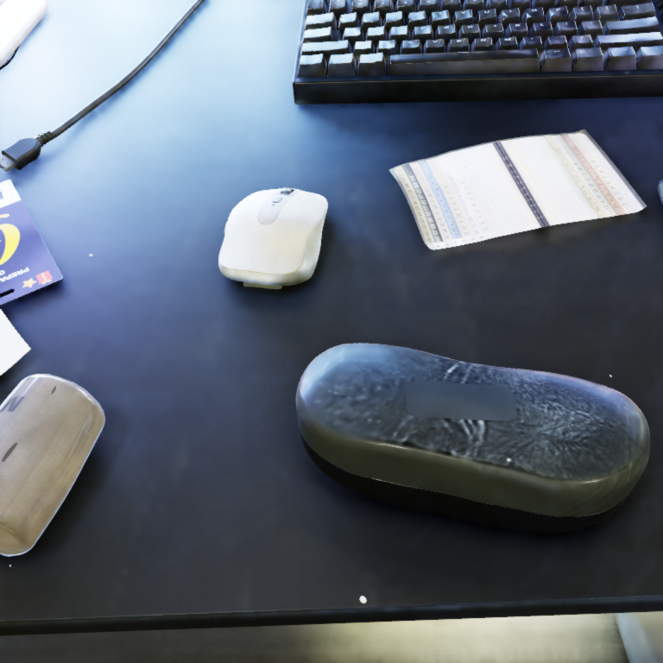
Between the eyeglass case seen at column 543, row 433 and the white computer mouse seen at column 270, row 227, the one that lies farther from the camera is the white computer mouse.
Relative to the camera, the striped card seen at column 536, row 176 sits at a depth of 21.3 inches.
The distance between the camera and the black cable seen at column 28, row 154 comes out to 23.6 inches.
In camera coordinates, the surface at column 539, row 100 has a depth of 24.1 inches.
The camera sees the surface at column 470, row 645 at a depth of 41.1 inches.
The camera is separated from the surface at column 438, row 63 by 23.8 inches.
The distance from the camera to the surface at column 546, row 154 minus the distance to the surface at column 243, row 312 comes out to 3.1 inches.
